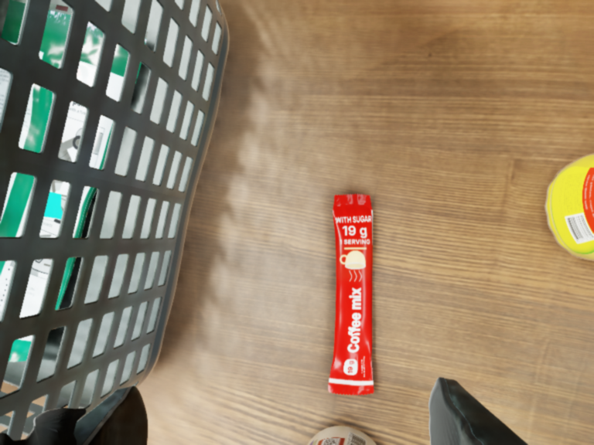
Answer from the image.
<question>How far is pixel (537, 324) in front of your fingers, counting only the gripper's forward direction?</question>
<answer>19.6 centimeters</answer>
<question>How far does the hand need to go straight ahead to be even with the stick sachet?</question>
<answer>21.8 centimeters</answer>
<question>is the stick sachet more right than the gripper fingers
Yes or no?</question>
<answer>Yes</answer>
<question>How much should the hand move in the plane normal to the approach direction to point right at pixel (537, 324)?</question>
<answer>Right: 18.1 centimeters, then down: 12.1 centimeters</answer>
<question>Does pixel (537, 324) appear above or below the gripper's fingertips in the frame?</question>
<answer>Above</answer>
